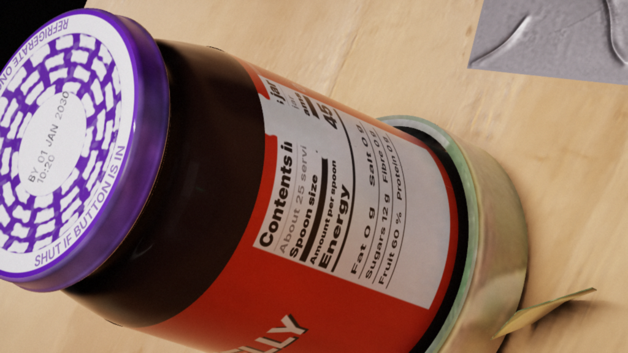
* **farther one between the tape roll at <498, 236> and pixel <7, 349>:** pixel <7, 349>
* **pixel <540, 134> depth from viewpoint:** 0.46 metres
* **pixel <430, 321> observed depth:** 0.43 metres
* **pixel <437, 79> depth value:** 0.49 metres
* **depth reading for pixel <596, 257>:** 0.44 metres
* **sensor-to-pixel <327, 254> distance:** 0.40 metres
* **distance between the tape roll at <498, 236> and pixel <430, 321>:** 0.03 metres
